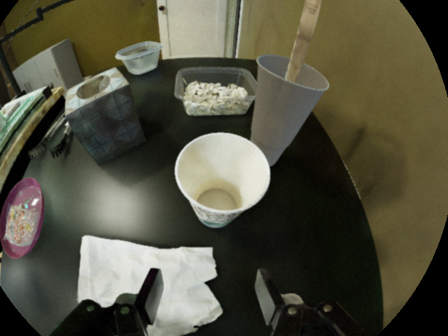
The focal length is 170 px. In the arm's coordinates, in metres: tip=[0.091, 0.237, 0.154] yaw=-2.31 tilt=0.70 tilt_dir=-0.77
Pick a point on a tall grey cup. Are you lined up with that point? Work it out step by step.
Tall grey cup: pixel (272, 89)
Going straight down, the gripper lands at: (207, 271)
Offset right in the picture ≈ 0.070 m
Offset up in the picture ≈ 0.169 m
Picture right, in the arm's axes = (cos(yaw), sin(yaw)) = (cos(-2.31), sin(-2.31)) = (-0.674, -0.739)
Picture up, in the arm's axes = (-sin(yaw), cos(yaw)) = (0.739, -0.674)
Move = offset right × picture right + offset up × picture up = 0.070 × (-0.674, -0.739) + 0.169 × (0.739, -0.674) = (0.078, -0.166) m
Goal = tip + move = (0.091, 0.237) + (0.078, -0.166) = (0.169, 0.071) m
Distance to move = √(0.078² + (-0.166)²) = 0.183 m
Lined up (within 0.02 m)? 0.183 ≥ 0.02, so no
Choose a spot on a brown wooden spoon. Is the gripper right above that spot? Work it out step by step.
Brown wooden spoon: pixel (300, 51)
Going straight down, the gripper lands at: (207, 271)
Offset right in the picture ≈ 0.123 m
Offset up in the picture ≈ 0.230 m
Picture right, in the arm's axes = (cos(yaw), sin(yaw)) = (cos(-2.31), sin(-2.31)) = (-0.674, -0.739)
Picture up, in the arm's axes = (-sin(yaw), cos(yaw)) = (0.739, -0.674)
Move = offset right × picture right + offset up × picture up = 0.123 × (-0.674, -0.739) + 0.230 × (0.739, -0.674) = (0.087, -0.246) m
Goal = tip + move = (0.091, 0.237) + (0.087, -0.246) = (0.178, -0.009) m
Distance to move = √(0.087² + (-0.246)²) = 0.261 m
Lined up (within 0.02 m)? 0.261 ≥ 0.02, so no
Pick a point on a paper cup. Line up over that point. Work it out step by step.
Paper cup: pixel (208, 178)
Going straight down, the gripper lands at: (207, 271)
Offset right in the picture ≈ 0.001 m
Offset up in the picture ≈ 0.124 m
Picture right, in the arm's axes = (cos(yaw), sin(yaw)) = (cos(-2.31), sin(-2.31)) = (-0.674, -0.739)
Picture up, in the arm's axes = (-sin(yaw), cos(yaw)) = (0.739, -0.674)
Move = offset right × picture right + offset up × picture up = 0.001 × (-0.674, -0.739) + 0.124 × (0.739, -0.674) = (0.091, -0.084) m
Goal = tip + move = (0.091, 0.237) + (0.091, -0.084) = (0.182, 0.153) m
Distance to move = √(0.091² + (-0.084)²) = 0.124 m
Lined up before the move (within 0.02 m)? 0.124 ≥ 0.02, so no
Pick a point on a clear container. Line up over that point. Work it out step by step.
Clear container: pixel (212, 108)
Going straight down, the gripper lands at: (207, 271)
Offset right in the picture ≈ 0.008 m
Offset up in the picture ≈ 0.302 m
Picture right, in the arm's axes = (cos(yaw), sin(yaw)) = (cos(-2.31), sin(-2.31)) = (-0.674, -0.739)
Picture up, in the arm's axes = (-sin(yaw), cos(yaw)) = (0.739, -0.674)
Move = offset right × picture right + offset up × picture up = 0.008 × (-0.674, -0.739) + 0.302 × (0.739, -0.674) = (0.218, -0.209) m
Goal = tip + move = (0.091, 0.237) + (0.218, -0.209) = (0.309, 0.028) m
Distance to move = √(0.218² + (-0.209)²) = 0.302 m
Lined up before the move (within 0.02 m)? 0.302 ≥ 0.02, so no
